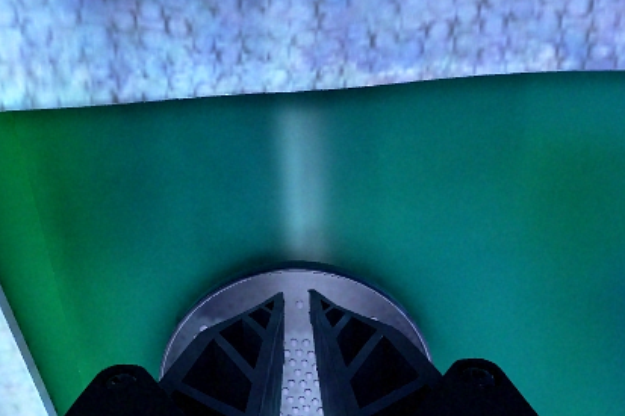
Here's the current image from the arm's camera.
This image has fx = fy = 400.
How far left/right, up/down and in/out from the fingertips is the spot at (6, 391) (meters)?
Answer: Go 0.11 meters to the left, 0.04 meters down and 0.02 meters forward.
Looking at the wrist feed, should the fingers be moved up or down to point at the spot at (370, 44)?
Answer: Up, in the camera frame.
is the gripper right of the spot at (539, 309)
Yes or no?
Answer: No.
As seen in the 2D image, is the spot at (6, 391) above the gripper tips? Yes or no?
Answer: No.
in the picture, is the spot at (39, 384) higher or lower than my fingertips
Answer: In the picture, the spot at (39, 384) appears lower than the fingertips.
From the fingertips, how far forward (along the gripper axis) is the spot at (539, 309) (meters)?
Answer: 0.02 meters more.
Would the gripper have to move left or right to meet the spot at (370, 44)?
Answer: Confirmed: right.
